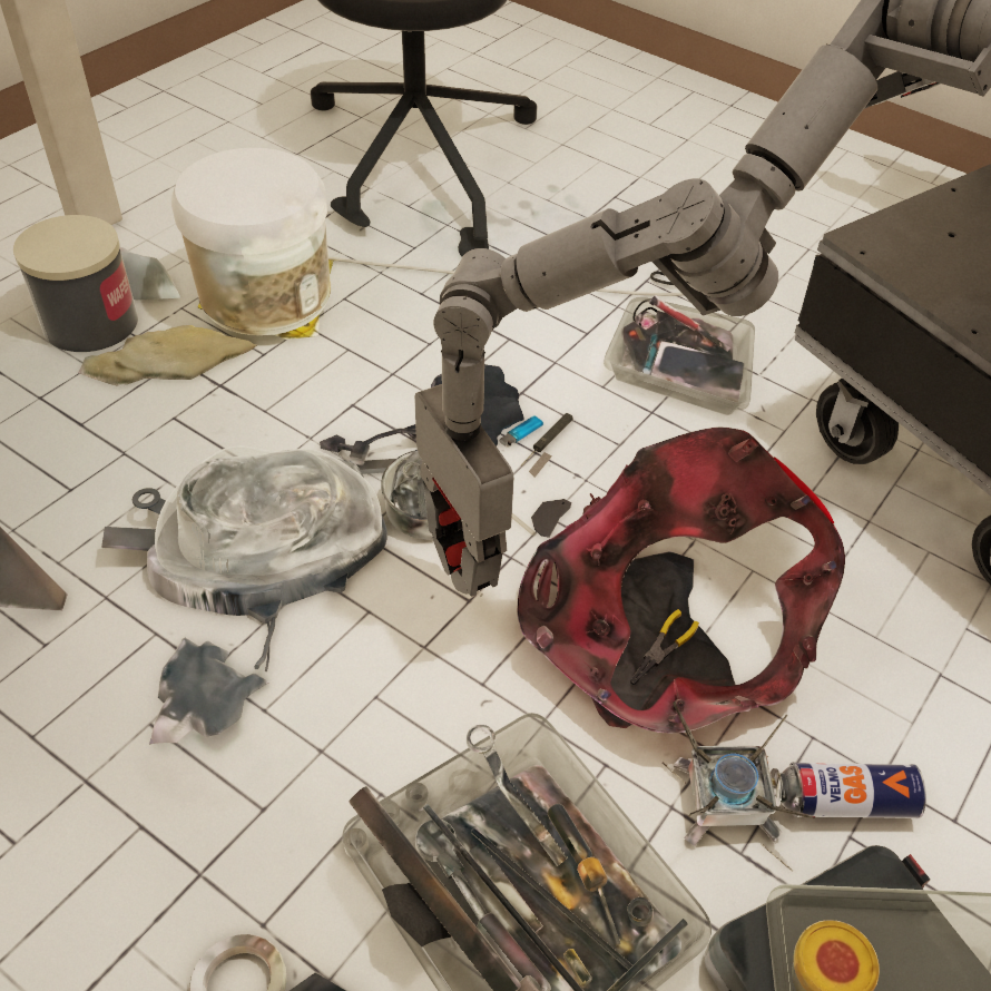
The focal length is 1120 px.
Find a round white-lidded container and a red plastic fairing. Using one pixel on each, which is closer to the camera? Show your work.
Round white-lidded container: at (261, 277), depth ~ 181.8 cm
Red plastic fairing: at (712, 501), depth ~ 159.5 cm
Compare the depths: 159.5 < 181.8
Closer to the camera: red plastic fairing
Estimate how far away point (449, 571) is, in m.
1.534
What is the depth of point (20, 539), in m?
1.616
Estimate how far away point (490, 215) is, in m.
2.245
